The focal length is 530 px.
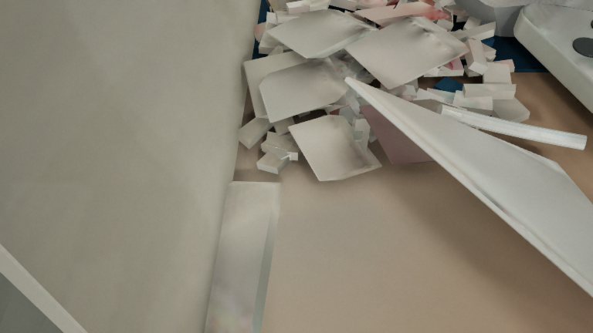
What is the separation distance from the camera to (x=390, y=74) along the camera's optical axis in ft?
0.64

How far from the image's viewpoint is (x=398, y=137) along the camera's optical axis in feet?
0.62

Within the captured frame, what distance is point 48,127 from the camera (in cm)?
9.2

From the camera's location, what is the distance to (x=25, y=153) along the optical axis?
0.280 feet

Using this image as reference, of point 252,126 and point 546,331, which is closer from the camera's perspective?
point 546,331

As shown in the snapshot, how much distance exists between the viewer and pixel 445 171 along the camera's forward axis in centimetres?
18.9

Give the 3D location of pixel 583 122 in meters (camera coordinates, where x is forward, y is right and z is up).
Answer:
(0.201, 0.108, 0.016)

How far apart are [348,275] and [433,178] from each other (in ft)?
0.16

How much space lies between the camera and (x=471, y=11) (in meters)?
0.23

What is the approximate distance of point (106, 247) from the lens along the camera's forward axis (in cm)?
10.5

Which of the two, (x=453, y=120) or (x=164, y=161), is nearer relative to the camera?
(x=164, y=161)

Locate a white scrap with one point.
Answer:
[398, 64]

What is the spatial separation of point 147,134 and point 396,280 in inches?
3.39

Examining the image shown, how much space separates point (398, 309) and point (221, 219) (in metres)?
0.06

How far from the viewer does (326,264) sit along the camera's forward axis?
0.17 metres

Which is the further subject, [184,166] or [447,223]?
[447,223]

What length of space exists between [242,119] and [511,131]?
99 mm

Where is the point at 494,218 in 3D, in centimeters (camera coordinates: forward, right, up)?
(17.5, 6.5, -1.7)
